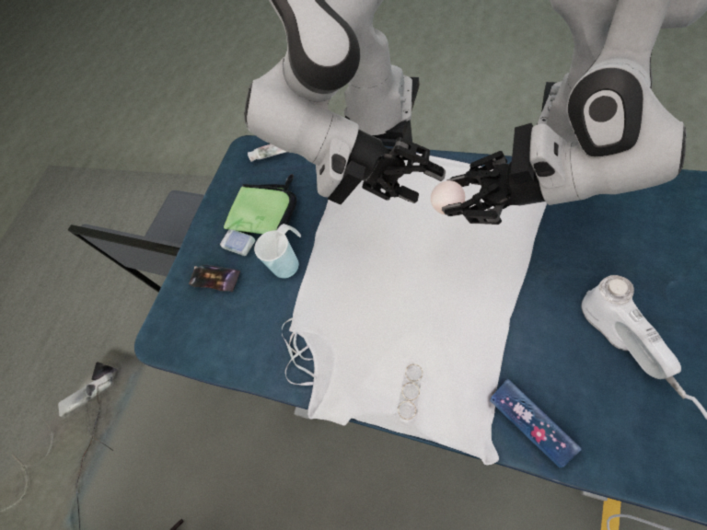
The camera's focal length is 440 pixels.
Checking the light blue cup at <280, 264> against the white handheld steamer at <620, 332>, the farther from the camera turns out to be the light blue cup.
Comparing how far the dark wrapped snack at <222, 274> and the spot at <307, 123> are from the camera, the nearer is the spot at <307, 123>.
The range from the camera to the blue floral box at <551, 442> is 75 cm.
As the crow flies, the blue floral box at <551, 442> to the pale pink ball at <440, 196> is 46 cm.
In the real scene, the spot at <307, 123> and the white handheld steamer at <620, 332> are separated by 67 cm, point to point.
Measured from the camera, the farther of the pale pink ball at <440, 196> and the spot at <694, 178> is the spot at <694, 178>.
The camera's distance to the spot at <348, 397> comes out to 88 cm.
